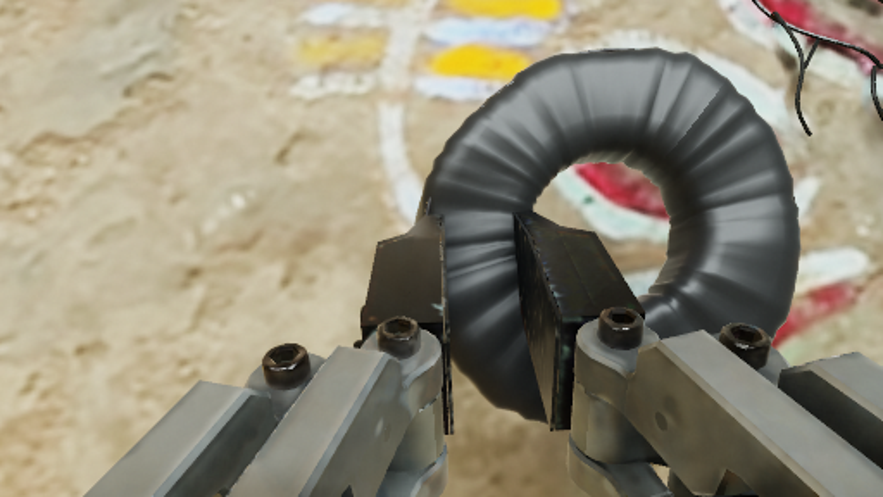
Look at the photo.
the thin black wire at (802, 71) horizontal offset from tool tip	11.0 cm to the right
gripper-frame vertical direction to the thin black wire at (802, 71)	up
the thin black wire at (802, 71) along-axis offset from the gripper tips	6.2 cm
